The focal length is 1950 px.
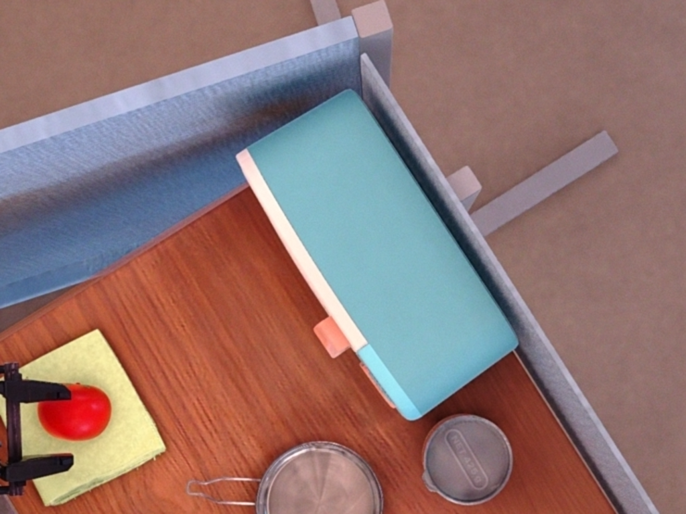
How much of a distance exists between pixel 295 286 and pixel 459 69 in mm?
788

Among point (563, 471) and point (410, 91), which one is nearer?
point (563, 471)

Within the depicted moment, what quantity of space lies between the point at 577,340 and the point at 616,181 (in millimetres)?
191

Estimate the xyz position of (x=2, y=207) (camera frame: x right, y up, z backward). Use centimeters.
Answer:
(-28.2, 4.1, -161.7)

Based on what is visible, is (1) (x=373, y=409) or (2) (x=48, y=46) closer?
(1) (x=373, y=409)

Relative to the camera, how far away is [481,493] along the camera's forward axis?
1.454 metres

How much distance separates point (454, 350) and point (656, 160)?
0.937m

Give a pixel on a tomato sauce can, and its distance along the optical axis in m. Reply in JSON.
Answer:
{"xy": [477, 475], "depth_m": 1.455}

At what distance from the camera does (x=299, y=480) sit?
1527 mm

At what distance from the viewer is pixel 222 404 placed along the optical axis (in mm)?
1535

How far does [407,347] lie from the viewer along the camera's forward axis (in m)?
1.383

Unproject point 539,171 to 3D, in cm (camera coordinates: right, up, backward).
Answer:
(22.6, 9.8, -224.1)

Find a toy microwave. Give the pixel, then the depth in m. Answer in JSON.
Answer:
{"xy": [417, 276], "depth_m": 1.386}

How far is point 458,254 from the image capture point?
4.549ft

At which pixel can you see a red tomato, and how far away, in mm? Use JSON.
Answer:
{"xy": [92, 409], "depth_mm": 1507}

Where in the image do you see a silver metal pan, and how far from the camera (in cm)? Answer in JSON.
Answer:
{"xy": [337, 466], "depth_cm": 152.8}

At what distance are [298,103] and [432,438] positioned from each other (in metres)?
0.304

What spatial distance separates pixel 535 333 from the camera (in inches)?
52.91

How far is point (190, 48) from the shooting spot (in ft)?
7.465

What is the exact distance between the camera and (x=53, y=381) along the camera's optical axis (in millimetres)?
1531

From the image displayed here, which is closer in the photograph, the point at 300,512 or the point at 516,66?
the point at 300,512
